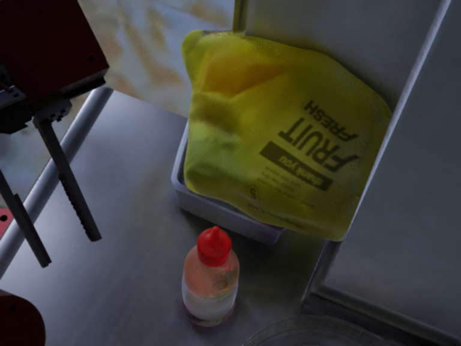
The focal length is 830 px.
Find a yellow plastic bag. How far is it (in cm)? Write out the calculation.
Position in the image: (251, 139)
Opposite edges: (250, 216), (295, 47)
Apparent span = sqrt((295 - 250)^2 + (216 - 47)^2) = 175 px
True span: about 17.3 cm
Depth = focal length * true span / apparent span = 830 * 17.3 / 175 = 82.1 cm
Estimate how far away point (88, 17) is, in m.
2.024
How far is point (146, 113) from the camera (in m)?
1.006
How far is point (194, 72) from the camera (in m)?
0.868
